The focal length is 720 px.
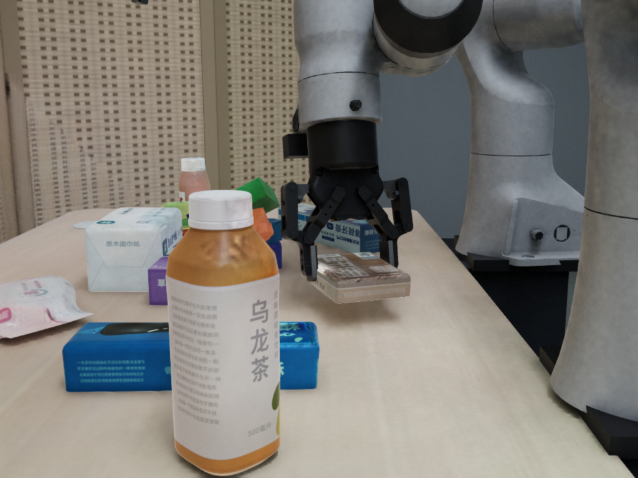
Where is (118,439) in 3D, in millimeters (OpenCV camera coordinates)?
(-137, 137, 492)

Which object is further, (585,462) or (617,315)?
(617,315)

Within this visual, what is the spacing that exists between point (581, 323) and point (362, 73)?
0.35 m

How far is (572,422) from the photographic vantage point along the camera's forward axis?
0.52 metres

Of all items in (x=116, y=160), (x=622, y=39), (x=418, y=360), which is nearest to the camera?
(x=622, y=39)

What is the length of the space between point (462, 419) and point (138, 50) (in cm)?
132.9

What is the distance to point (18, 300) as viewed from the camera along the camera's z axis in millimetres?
717

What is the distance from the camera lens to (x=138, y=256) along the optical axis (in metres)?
0.85

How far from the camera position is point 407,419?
52.1 centimetres

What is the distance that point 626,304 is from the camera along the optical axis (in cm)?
49.2

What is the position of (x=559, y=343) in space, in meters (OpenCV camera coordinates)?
(0.328, 0.143, 0.989)

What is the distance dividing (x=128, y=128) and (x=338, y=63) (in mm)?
1009

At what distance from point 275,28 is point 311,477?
1533 millimetres

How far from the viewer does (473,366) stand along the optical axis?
0.62 meters

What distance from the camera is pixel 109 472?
0.45 metres

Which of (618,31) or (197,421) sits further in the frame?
(618,31)

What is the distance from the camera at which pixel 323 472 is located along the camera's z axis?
1.472 ft

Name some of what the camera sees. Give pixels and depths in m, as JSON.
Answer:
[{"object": "white tissue pack", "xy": [133, 241], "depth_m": 0.845}, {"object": "orange drink bottle", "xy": [241, 338], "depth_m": 0.424}, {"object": "pink wet wipes pack", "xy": [55, 302], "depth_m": 0.732}, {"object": "blue small box", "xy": [125, 359], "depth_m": 0.564}, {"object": "brown package", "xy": [373, 280], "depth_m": 0.710}]
